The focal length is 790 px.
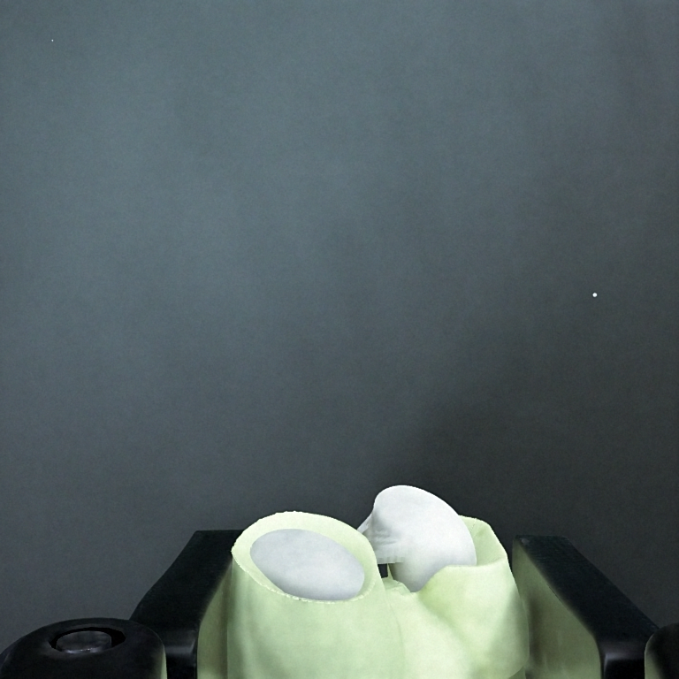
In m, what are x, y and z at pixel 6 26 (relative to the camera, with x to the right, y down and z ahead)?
(-0.059, -0.056, 0.141)

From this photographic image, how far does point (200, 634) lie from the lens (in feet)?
0.229

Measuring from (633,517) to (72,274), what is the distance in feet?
0.362

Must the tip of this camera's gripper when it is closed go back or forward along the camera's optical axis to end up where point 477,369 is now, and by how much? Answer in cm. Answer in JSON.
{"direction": "forward", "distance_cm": 3.7}

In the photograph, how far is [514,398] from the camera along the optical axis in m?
0.143

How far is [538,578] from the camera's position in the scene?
0.089 metres

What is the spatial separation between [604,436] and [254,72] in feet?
0.297

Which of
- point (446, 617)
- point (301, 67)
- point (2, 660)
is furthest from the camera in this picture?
point (301, 67)

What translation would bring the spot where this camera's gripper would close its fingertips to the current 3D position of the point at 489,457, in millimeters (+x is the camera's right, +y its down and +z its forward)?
(22, -14, 37)

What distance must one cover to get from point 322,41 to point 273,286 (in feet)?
0.146

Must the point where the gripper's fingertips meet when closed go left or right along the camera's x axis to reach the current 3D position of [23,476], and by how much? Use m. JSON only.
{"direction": "left", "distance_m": 0.062}

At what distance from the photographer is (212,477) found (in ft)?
0.471

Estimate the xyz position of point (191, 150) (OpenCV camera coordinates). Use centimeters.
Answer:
(-2.6, -3.4, 14.2)

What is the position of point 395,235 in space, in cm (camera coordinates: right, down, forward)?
(1.0, -1.9, 14.2)

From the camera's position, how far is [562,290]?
14.2cm

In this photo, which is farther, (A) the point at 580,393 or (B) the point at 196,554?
(A) the point at 580,393

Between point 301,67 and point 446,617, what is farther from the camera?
point 301,67

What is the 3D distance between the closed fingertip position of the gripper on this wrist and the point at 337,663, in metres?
0.026

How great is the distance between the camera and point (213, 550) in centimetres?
9.3

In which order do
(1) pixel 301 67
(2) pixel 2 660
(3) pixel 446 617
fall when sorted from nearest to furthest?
(2) pixel 2 660 < (3) pixel 446 617 < (1) pixel 301 67

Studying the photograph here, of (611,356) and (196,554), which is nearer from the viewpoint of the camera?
(196,554)

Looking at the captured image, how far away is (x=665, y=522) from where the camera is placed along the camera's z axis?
14.3 centimetres

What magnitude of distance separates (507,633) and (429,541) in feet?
0.044

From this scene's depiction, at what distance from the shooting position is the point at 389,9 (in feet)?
0.460

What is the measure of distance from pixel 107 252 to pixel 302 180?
0.037 metres

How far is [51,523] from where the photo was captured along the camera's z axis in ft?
0.473
